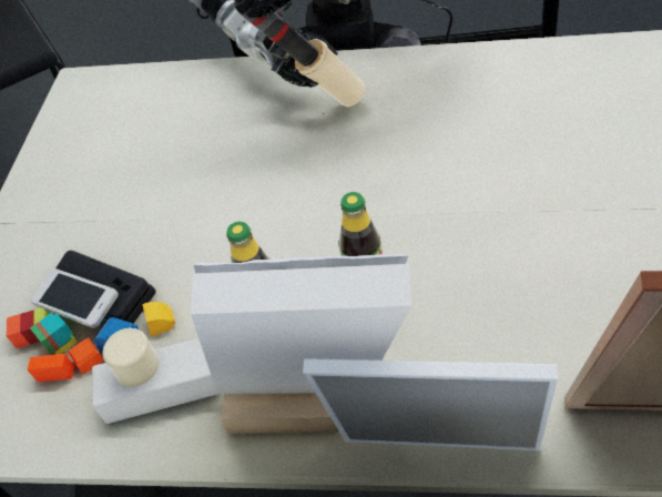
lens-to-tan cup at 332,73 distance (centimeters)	114.4
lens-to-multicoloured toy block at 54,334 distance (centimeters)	97.8
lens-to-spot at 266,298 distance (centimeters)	59.8
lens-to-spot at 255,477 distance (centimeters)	85.7
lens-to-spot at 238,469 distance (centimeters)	86.6
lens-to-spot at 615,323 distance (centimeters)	55.9
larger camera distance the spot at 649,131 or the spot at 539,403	spot at 649,131
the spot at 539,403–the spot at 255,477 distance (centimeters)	34.2
